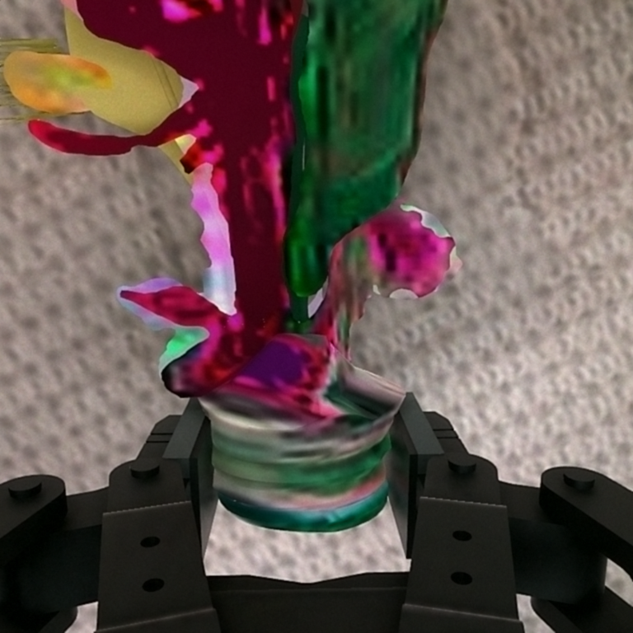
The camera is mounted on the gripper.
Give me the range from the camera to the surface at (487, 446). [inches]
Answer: Close to 7.9 inches.
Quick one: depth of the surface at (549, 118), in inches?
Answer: It's about 7.1 inches away.
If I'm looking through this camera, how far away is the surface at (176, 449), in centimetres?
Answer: Depth: 12.3 centimetres.
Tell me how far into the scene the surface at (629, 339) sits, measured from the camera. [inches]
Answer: Somewhere near 7.7 inches.
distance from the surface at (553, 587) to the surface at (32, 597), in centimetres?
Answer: I'd say 8.4 centimetres.
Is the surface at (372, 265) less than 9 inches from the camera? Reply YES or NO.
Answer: YES.
